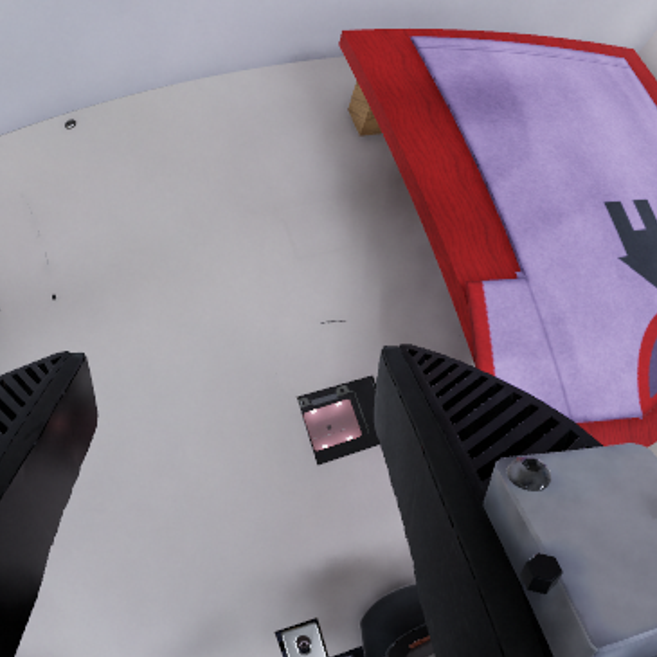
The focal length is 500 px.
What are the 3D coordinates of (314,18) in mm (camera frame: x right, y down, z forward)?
(-9, -342, 480)

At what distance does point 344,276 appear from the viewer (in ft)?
1.512

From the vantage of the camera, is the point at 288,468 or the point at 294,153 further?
the point at 294,153

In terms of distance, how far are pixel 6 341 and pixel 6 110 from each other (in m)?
0.255

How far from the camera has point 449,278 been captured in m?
0.373

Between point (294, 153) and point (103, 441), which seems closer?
point (103, 441)

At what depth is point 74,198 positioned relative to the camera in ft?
1.439

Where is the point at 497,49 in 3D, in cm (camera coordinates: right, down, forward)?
(18.4, -29.4, 45.4)

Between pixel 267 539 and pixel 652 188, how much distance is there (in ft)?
1.661

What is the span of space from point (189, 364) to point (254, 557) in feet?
0.560

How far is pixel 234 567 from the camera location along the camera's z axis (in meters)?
0.367

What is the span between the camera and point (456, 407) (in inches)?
3.88

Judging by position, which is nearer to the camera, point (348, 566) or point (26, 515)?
point (26, 515)

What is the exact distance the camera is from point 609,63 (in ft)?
1.629

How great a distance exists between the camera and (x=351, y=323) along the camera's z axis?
44.8cm

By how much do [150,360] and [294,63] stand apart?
385 millimetres

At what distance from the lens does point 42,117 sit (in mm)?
457
